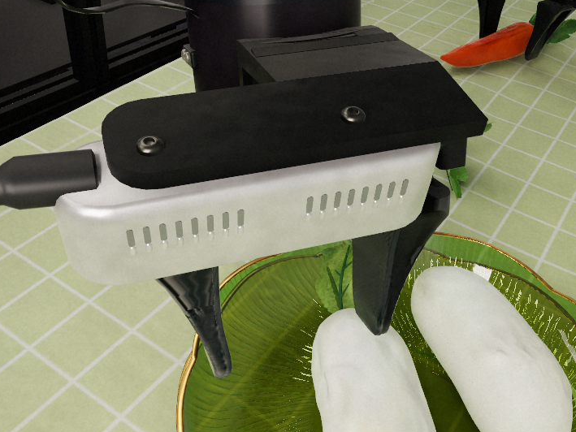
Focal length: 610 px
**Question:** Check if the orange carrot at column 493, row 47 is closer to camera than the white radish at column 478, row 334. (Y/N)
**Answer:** N.

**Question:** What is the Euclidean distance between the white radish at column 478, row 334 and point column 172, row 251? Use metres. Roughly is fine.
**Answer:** 0.23

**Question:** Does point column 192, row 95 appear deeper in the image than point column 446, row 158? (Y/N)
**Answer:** N.

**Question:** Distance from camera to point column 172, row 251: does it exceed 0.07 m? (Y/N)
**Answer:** Y.

